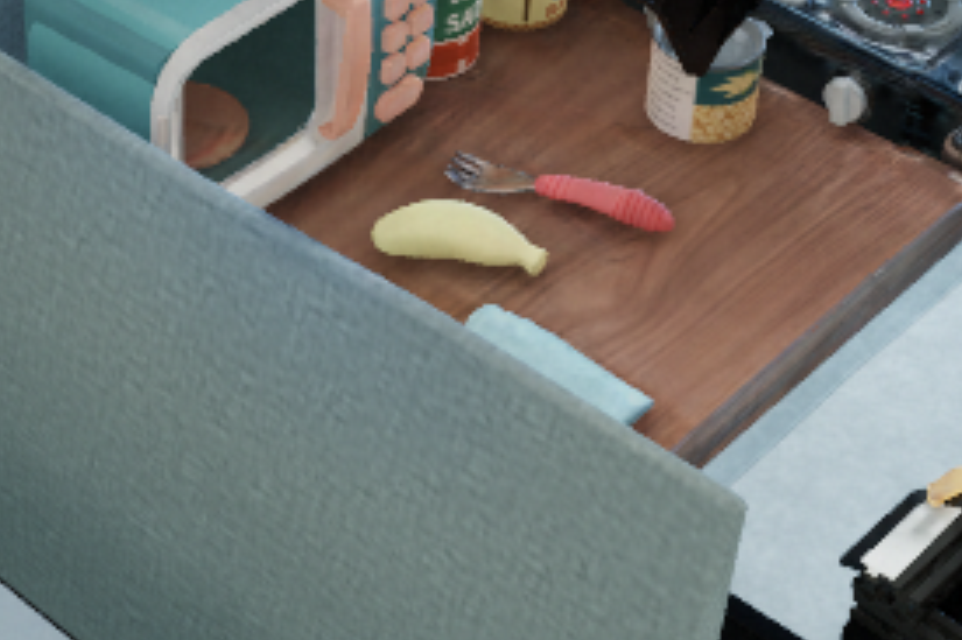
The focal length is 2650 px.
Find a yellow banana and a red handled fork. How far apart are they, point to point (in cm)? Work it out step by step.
Yellow banana: pixel (432, 229), depth: about 144.7 cm
Red handled fork: pixel (554, 187), depth: about 150.6 cm
Difference in the image plane: about 6.6 cm
Depth difference = 150.6 - 144.7 = 5.9 cm
Total distance = sqrt(difference in the image plane^2 + depth difference^2) = sqrt(6.6^2 + 5.9^2) = 8.9 cm
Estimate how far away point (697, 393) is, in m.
1.408
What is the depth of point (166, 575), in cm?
141.0
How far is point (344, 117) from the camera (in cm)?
147.2
